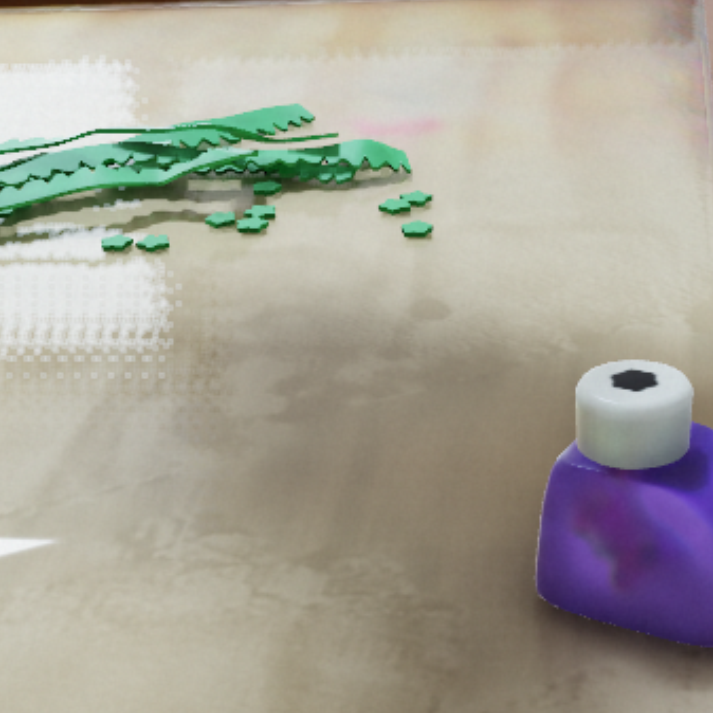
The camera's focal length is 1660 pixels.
Can you measure the green strip at (58, 161) to the purple craft punch at (608, 542)? A rough figure will do.
=> The distance of the green strip at (58, 161) from the purple craft punch at (608, 542) is about 21 centimetres.
Can you measure the spot at (142, 119) to the spot at (170, 419)? A rough figure will do.
=> The distance of the spot at (142, 119) from the spot at (170, 419) is about 18 centimetres.
Can you measure the spot at (661, 183) to the spot at (614, 108)? A rough figure will do.
=> The distance of the spot at (661, 183) from the spot at (614, 108) is about 6 centimetres.
Can you measure the spot at (398, 301) to the spot at (430, 394)? A rough figure will do.
=> The distance of the spot at (398, 301) from the spot at (430, 394) is about 4 centimetres.
which is nearer, the green strip at (58, 161) or the purple craft punch at (608, 542)
=> Between the green strip at (58, 161) and the purple craft punch at (608, 542), the one that comes first in depth is the purple craft punch.
checking depth order, the spot at (398, 301) or the spot at (614, 108) nearer the camera?
=> Of the spot at (614, 108) and the spot at (398, 301), the one nearer the lens is the spot at (398, 301).
